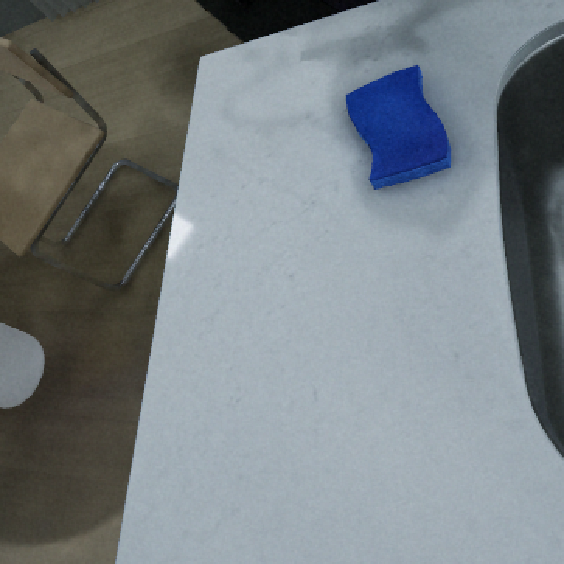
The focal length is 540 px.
* **the blue sponge at x=400, y=135 width, estimated (m):** 0.070
* **farther from lens, the blue sponge at x=400, y=135 or the dining chair at x=14, y=205:** dining chair
* **distance the dining chair at x=14, y=205 to the blue sponge at x=400, y=135 (m):** 1.407
